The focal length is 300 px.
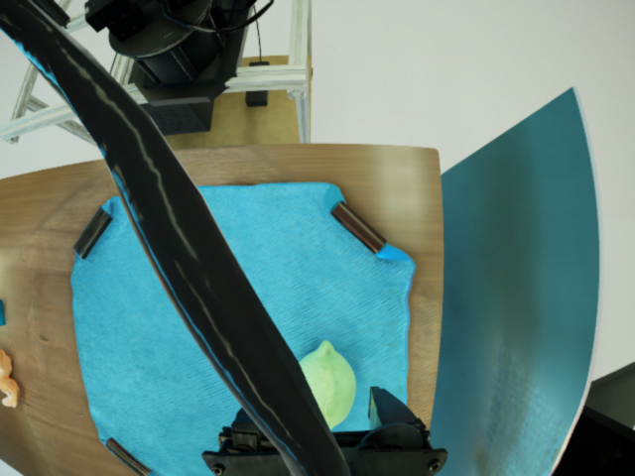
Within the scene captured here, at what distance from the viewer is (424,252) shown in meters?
0.218

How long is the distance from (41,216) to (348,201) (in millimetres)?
300

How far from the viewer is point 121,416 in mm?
202

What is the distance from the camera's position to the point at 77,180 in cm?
21.7

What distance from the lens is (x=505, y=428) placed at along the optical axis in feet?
0.781

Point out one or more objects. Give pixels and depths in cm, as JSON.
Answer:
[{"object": "chicken wing", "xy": [8, 388], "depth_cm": 18.6}]

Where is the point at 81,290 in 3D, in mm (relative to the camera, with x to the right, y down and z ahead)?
(-208, 46, 209)

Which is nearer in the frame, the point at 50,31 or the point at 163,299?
the point at 50,31

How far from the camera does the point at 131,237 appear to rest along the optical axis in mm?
213

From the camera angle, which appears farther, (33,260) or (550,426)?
(33,260)

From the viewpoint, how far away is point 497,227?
0.990ft

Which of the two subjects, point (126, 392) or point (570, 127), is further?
point (126, 392)

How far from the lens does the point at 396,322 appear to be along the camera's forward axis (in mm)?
212

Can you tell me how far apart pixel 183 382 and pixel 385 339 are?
162 millimetres

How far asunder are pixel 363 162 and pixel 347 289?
0.095m

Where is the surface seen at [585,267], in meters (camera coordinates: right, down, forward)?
(0.206, 0.022, 0.167)

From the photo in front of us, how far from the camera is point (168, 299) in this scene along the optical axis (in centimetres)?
21.0

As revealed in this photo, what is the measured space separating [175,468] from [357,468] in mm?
225
